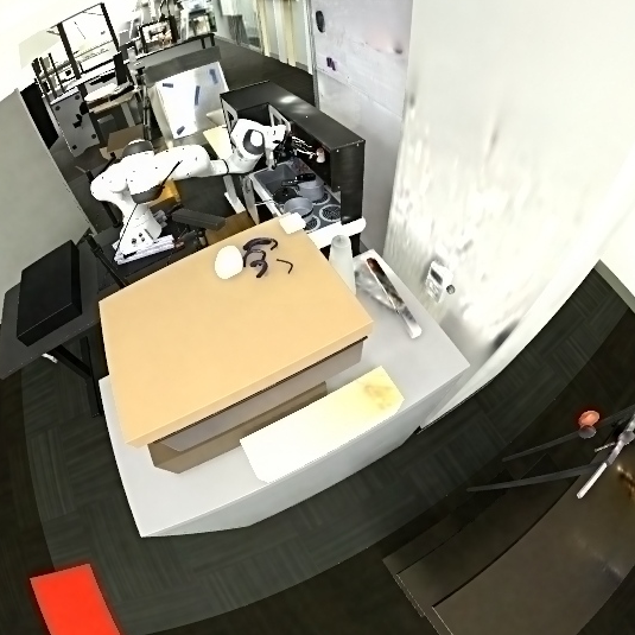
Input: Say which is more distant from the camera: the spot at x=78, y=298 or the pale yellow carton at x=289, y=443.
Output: the spot at x=78, y=298
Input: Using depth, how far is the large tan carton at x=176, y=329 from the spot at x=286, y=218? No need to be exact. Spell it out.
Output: thirty-two centimetres
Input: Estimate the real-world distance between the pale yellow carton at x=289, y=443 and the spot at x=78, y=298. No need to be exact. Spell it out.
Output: one hundred twenty-seven centimetres
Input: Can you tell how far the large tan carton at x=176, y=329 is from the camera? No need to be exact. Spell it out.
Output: fifty-nine centimetres
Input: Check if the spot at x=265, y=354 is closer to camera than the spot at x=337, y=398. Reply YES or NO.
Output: YES
